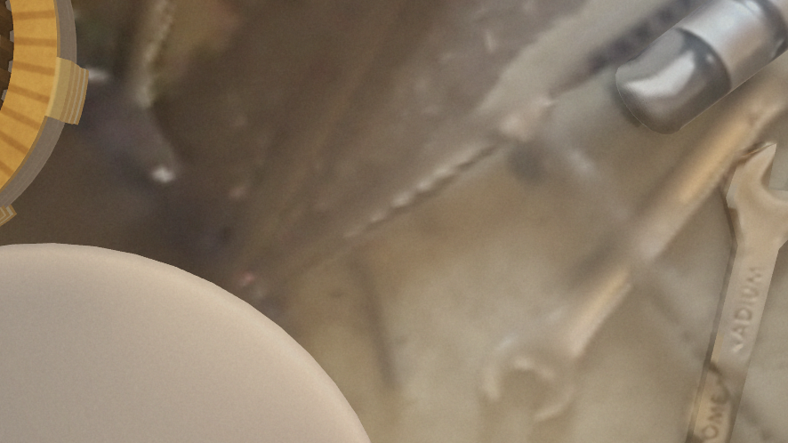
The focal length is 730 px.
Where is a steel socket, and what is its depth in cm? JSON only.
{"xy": [699, 75], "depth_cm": 18.8}
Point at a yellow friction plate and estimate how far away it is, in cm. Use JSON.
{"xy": [28, 100], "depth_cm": 19.4}
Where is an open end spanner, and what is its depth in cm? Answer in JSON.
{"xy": [759, 227], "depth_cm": 21.7}
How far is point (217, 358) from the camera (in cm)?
12.0
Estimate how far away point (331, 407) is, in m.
0.122
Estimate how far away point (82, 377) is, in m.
0.121
